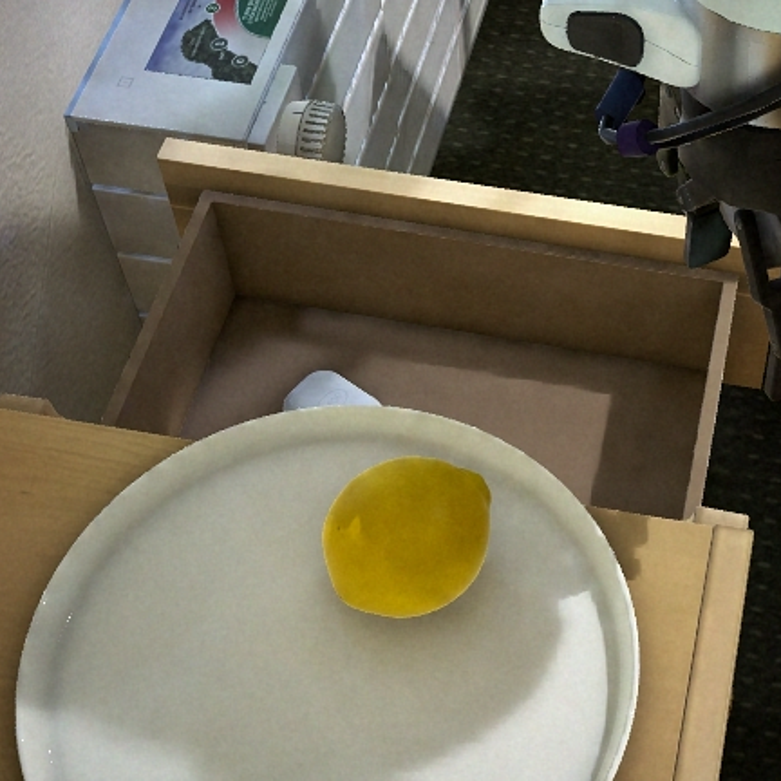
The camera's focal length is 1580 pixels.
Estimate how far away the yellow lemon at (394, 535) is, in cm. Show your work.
True size ≈ 7.1 cm
Opposite edges: (322, 532), (487, 541)
Apparent size = √((487 - 322)² + (541 - 532)²) = 165 px
Depth = focal length · true size / apparent size = 1580 · 7.1 / 165 = 68.0 cm
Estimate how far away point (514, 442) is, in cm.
98.0
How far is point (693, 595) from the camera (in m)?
0.726
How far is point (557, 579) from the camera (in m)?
0.720
